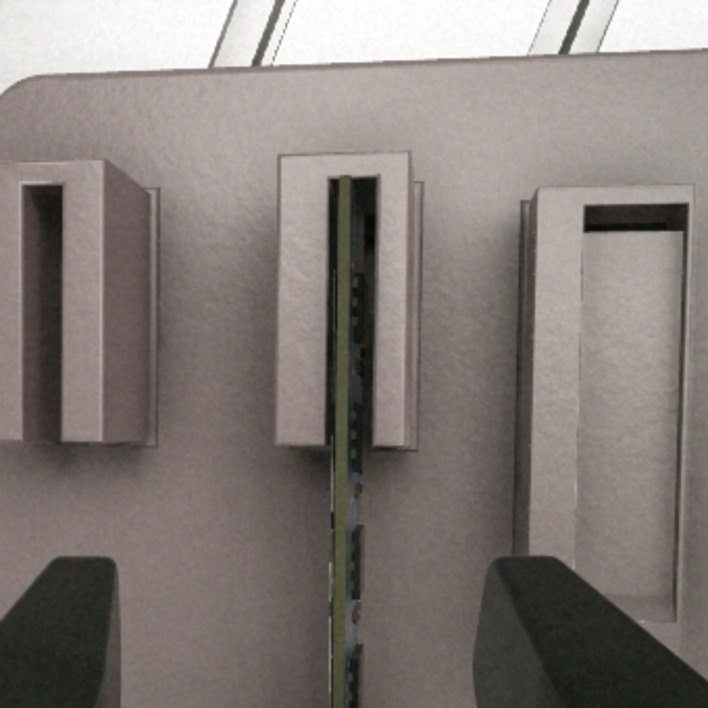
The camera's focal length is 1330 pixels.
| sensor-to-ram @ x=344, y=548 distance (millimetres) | 147 |
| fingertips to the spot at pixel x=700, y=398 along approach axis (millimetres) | 76 |
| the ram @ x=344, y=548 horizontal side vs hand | right |
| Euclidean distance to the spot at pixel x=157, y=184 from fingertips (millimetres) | 104 |
